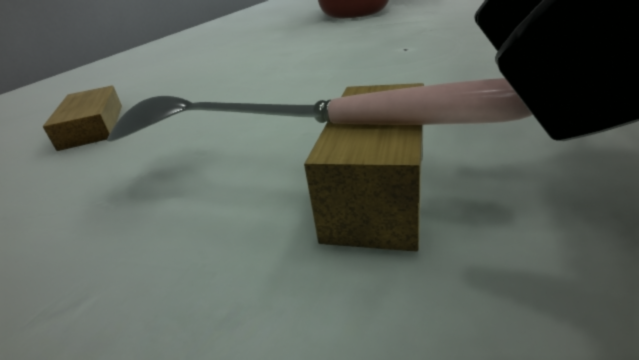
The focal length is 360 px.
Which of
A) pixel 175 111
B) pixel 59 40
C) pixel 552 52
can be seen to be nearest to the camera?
pixel 552 52

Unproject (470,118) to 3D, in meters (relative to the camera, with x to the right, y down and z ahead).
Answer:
(0.039, -0.016, 0.093)

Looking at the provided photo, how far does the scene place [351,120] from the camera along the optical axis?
0.106 m

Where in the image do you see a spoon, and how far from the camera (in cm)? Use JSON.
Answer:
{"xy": [490, 105], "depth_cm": 9.0}

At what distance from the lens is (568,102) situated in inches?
2.50

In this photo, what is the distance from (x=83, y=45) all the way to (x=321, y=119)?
397 mm

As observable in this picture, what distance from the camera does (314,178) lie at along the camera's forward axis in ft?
0.309

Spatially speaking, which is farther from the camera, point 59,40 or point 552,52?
point 59,40

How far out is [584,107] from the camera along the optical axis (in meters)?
0.063

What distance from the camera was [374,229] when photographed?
3.88 inches

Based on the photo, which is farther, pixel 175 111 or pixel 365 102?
pixel 175 111

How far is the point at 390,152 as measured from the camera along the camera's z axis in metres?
0.091

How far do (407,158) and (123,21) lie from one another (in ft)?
1.521

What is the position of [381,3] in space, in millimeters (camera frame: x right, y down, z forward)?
(72, -203, 417)

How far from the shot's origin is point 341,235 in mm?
103

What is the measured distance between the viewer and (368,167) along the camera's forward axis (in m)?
0.088

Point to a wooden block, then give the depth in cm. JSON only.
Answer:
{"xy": [92, 126], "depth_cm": 19.0}

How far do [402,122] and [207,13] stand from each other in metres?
0.562

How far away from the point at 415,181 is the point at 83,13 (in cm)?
44.1
